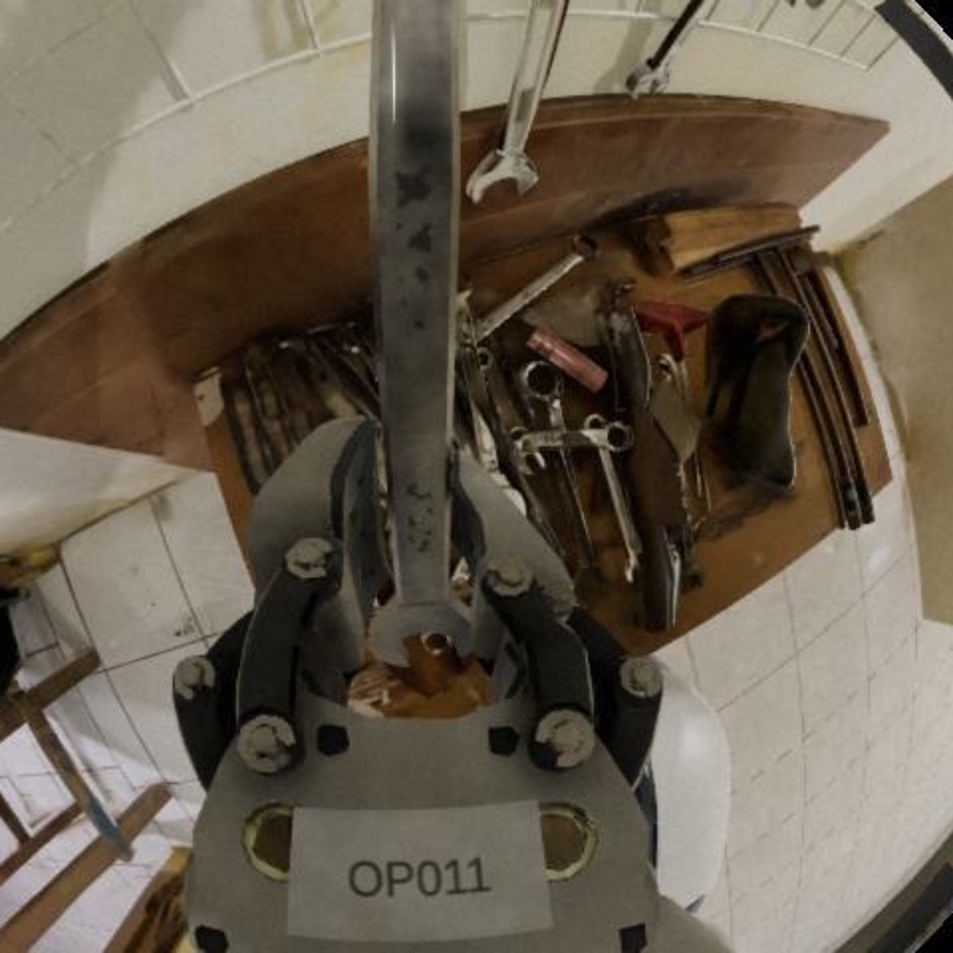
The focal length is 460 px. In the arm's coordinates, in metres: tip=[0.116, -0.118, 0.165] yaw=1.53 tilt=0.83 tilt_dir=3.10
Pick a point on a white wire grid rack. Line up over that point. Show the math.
White wire grid rack: at (78, 163)
Going straight down, the gripper lands at: (423, 475)
Gap right in the picture ≈ -0.155 m
Gap up in the picture ≈ 0.133 m
Picture right, in the arm's axes = (cos(yaw), sin(yaw)) = (cos(1.53), sin(1.53)) = (0.041, 0.999)
Picture up, in the arm's axes = (-sin(yaw), cos(yaw)) = (-0.999, 0.041)
Move = gap right × picture right + gap up × picture up = -0.155 × (0.041, 0.999) + 0.133 × (-0.999, 0.041) = (-0.139, -0.149) m
Target = tip + move = (0.116, -0.118) + (-0.139, -0.149) = (-0.023, -0.267) m
Length of the move = √((-0.139)² + (-0.149)²) = 0.204 m
Already lined up (within 0.02 m)? 0.204 ≥ 0.02, so no
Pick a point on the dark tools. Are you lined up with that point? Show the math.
Dark tools: at (237, 388)
Going straight down, the gripper lands at: (423, 475)
Gap right in the picture ≈ -0.141 m
Gap up in the picture ≈ 0.066 m
Picture right, in the arm's axes = (cos(yaw), sin(yaw)) = (cos(1.53), sin(1.53)) = (0.041, 0.999)
Picture up, in the arm's axes = (-sin(yaw), cos(yaw)) = (-0.999, 0.041)
Move = gap right × picture right + gap up × picture up = -0.141 × (0.041, 0.999) + 0.066 × (-0.999, 0.041) = (-0.072, -0.138) m
Target = tip + move = (0.116, -0.118) + (-0.072, -0.138) = (0.044, -0.256) m
Length of the move = √((-0.072)² + (-0.138)²) = 0.156 m
Lined up (within 0.02 m)? 0.156 ≥ 0.02, so no
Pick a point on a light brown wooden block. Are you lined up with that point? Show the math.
Light brown wooden block: at (715, 231)
Going straight down, the gripper lands at: (423, 475)
Gap right in the picture ≈ 0.250 m
Gap up in the picture ≈ 0.210 m
Picture right, in the arm's axes = (cos(yaw), sin(yaw)) = (cos(1.53), sin(1.53)) = (0.041, 0.999)
Picture up, in the arm's axes = (-sin(yaw), cos(yaw)) = (-0.999, 0.041)
Move = gap right × picture right + gap up × picture up = 0.250 × (0.041, 0.999) + 0.210 × (-0.999, 0.041) = (-0.200, 0.258) m
Target = tip + move = (0.116, -0.118) + (-0.200, 0.258) = (-0.084, 0.140) m
Length of the move = √((-0.200)² + 0.258²) = 0.326 m
Lined up (within 0.02 m)? 0.326 ≥ 0.02, so no
